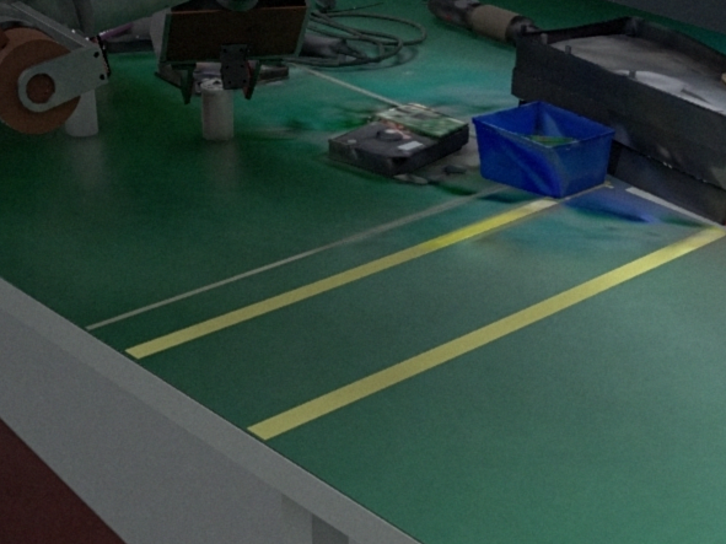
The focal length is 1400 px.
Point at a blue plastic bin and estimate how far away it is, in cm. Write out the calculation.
Position in the image: (504, 163)
Opposite edges: (474, 128), (606, 167)
Apparent span = √((606 − 474)² + (167 − 128)²) = 138 px
True span ≈ 15.1 cm
Distance = focal length × true span / apparent span = 1400 × 15.1 / 138 = 153.2 cm
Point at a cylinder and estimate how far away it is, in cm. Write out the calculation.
Position in the image: (210, 91)
Opposite edges: (216, 78), (216, 141)
Apparent span = 141 − 78 = 63 px
True span ≈ 6.9 cm
Distance = focal length × true span / apparent span = 1400 × 6.9 / 63 = 153.3 cm
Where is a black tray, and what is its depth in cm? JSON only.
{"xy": [522, 86], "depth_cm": 162.6}
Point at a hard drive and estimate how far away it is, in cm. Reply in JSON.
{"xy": [404, 134], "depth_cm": 157.3}
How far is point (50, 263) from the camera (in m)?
1.291
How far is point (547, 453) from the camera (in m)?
1.063
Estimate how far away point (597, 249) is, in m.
1.396
